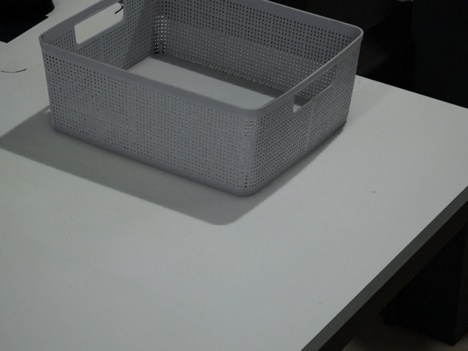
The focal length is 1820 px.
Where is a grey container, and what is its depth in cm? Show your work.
Location: (106, 109)
Edge pixels: (39, 36), (341, 124)
Apparent span = √((341 − 39)² + (124 − 36)²) = 315 px
Real span ≈ 40.7 cm
Depth = focal length × real span ÷ apparent span = 1820 × 40.7 ÷ 315 = 235.2 cm
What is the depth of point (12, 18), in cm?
262.9
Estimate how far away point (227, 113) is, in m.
2.183
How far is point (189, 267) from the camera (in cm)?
210.3
